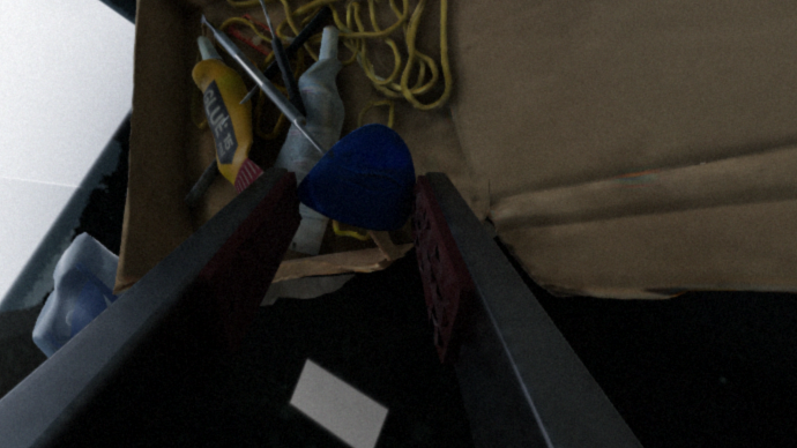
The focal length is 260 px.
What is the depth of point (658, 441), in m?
0.090
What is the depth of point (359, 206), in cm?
7.1
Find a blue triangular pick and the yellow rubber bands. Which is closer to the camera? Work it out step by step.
Blue triangular pick: pixel (352, 173), depth ≈ 6.7 cm
Yellow rubber bands: pixel (411, 59), depth ≈ 11.9 cm
Depths: 6.7 < 11.9
Closer to the camera: blue triangular pick
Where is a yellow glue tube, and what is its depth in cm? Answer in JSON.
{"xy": [232, 144], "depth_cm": 12.1}
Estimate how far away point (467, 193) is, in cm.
10.9
